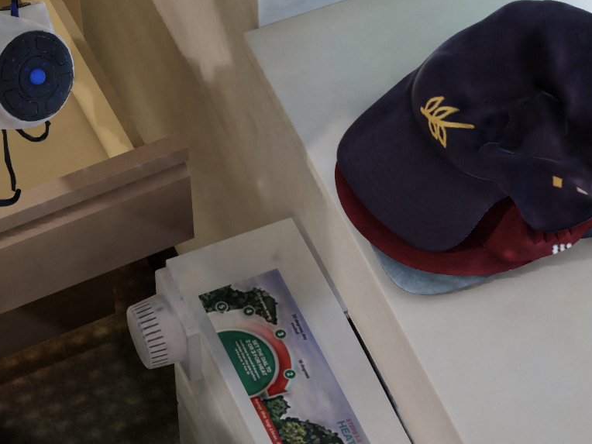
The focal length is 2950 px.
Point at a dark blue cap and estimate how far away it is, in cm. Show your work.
Pixel: (547, 82)
Edges: (442, 43), (566, 229)
Size in pixels = √((566 - 442)² + (229 - 43)²) = 224 px
Physical size ≈ 18.8 cm
Distance = focal length × physical size / size in pixels = 2950 × 18.8 / 224 = 247.6 cm
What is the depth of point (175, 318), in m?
2.622
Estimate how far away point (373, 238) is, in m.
2.405
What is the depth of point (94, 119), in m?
2.800
